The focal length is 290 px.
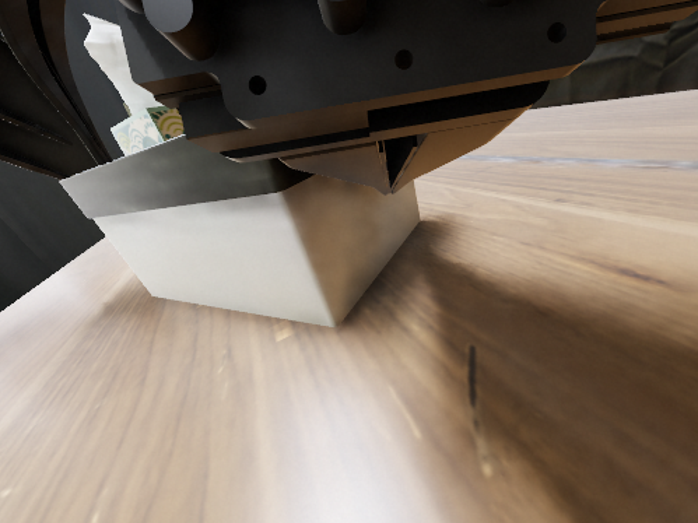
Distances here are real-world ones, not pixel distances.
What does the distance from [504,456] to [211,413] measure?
9.1cm

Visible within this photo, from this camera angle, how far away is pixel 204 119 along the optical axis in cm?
4.8

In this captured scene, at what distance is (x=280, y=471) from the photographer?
0.075 metres

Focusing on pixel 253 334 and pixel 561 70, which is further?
pixel 253 334

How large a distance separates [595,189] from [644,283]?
0.097 meters

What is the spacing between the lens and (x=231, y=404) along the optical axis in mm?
101

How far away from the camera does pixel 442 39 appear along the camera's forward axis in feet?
0.124

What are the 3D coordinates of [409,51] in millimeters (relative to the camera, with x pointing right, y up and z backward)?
(8, 28, -38)

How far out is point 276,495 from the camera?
7.0 centimetres

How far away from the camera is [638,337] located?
2.92 inches

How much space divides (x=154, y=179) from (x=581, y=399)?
162 millimetres

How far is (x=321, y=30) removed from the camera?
0.130 feet

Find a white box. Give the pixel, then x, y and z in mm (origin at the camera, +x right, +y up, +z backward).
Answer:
(181, 248), at (-81, 6, -150)

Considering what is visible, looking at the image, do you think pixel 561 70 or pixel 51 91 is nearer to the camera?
pixel 561 70

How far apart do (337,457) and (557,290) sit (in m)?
0.094

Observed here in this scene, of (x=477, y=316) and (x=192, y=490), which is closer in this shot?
(x=192, y=490)

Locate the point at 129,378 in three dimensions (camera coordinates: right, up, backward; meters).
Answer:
(-0.095, -0.052, -0.134)

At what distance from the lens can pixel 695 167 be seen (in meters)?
0.148
